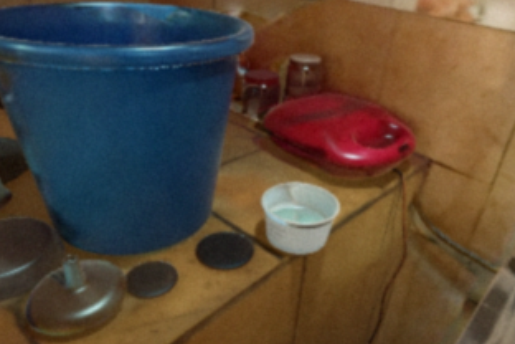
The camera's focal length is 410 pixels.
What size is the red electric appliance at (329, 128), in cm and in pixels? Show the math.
Physical size ≈ 24.9 cm
Edge pixels: (280, 104), (399, 163)
Apparent size = √((399 - 280)² + (163 - 104)²) = 133 px
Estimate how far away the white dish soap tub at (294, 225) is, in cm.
52.6
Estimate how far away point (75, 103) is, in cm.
39.0
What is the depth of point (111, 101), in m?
0.39
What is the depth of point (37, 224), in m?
0.52
